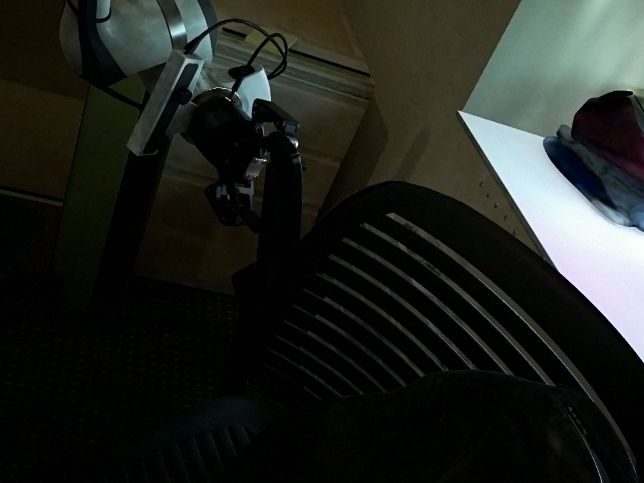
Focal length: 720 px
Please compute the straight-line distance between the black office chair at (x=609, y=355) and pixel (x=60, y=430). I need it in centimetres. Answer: About 107.3 cm
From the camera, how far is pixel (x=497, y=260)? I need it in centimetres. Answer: About 75.5 cm
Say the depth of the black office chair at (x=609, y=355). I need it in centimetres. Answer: About 66.8 cm
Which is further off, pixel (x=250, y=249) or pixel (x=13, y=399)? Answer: Pixel (x=250, y=249)
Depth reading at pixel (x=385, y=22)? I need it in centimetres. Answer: About 187.6 cm
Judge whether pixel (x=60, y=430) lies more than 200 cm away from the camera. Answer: No
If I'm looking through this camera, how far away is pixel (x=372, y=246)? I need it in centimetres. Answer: About 80.1 cm
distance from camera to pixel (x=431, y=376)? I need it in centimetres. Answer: About 71.3 cm
